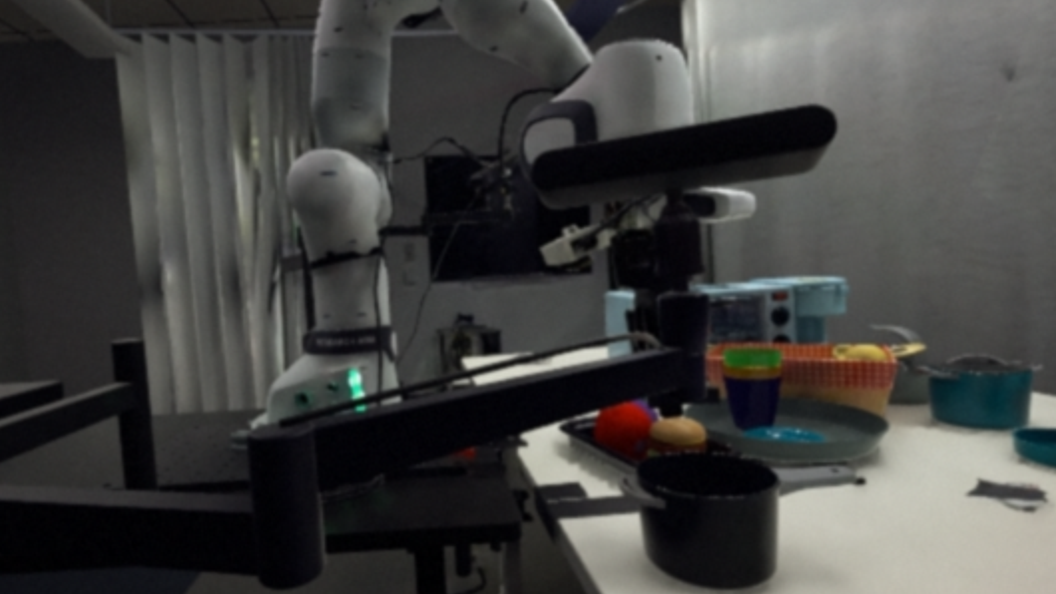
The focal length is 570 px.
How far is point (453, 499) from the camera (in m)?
0.64
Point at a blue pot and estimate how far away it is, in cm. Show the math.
Position in the image: (965, 393)
Edge pixels: (980, 374), (983, 430)
Size in the image = sqrt((983 - 980)^2 + (430 - 374)^2) = 56 px
Actual size ≈ 7.8 cm
Distance = focal length * actual size / size in the image = 570 * 7.8 / 56 = 79.4 cm
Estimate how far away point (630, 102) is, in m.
0.51
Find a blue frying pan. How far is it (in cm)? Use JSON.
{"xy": [1035, 447], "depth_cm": 66.4}
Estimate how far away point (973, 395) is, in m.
0.80
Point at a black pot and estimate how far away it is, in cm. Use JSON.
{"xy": [692, 521], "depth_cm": 45.4}
